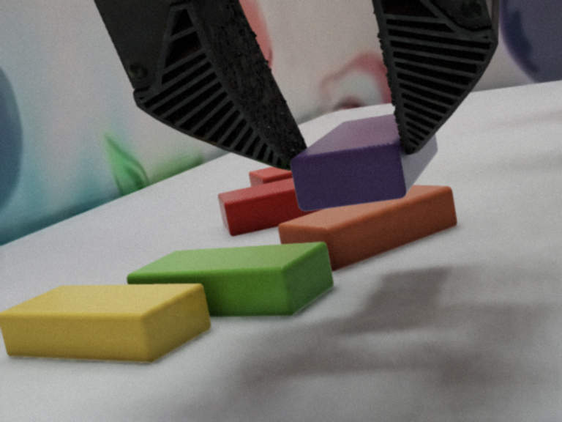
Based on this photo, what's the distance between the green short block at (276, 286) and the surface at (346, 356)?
Approximately 0.049 m.
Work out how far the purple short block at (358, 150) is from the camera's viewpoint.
Approximately 0.273 m.
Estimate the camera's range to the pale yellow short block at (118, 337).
Approximately 0.300 m.
